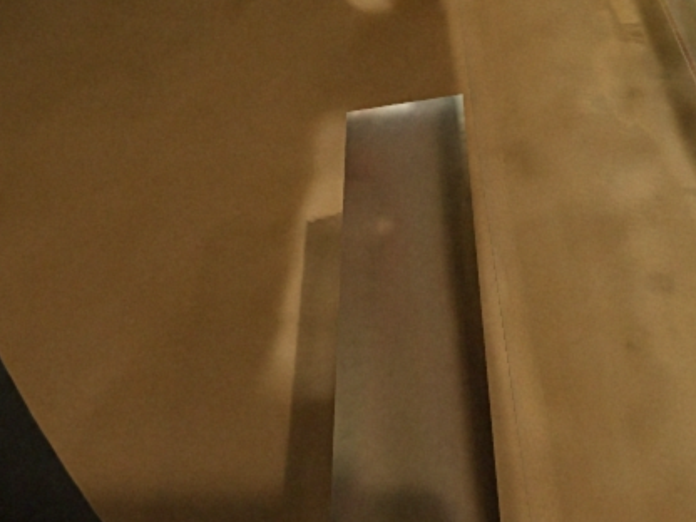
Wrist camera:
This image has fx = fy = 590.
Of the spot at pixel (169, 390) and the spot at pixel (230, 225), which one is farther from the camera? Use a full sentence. Of the pair the spot at pixel (230, 225) and the spot at pixel (169, 390), the one farther out is the spot at pixel (230, 225).
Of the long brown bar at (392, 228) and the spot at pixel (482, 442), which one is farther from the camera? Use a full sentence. Of the pair the spot at pixel (482, 442) and the long brown bar at (392, 228), the one farther out is the long brown bar at (392, 228).
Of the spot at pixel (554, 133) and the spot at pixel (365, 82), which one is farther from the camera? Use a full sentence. Of the pair the spot at pixel (365, 82) and the spot at pixel (554, 133), the one farther out is the spot at pixel (365, 82).
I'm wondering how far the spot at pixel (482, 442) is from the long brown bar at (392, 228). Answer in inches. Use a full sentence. The estimated distance from the spot at pixel (482, 442) to the long brown bar at (392, 228) is 2.2 inches.
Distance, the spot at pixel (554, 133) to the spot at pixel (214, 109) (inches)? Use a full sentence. Measured point to point, the spot at pixel (554, 133) and the spot at pixel (214, 109) are 5.7 inches apart.
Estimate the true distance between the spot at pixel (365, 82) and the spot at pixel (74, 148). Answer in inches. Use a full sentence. The direct distance between the spot at pixel (365, 82) and the spot at pixel (74, 148) works out to 4.9 inches.
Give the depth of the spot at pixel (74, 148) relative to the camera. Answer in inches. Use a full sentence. Measured from the camera, the spot at pixel (74, 148) is 10.2 inches away.
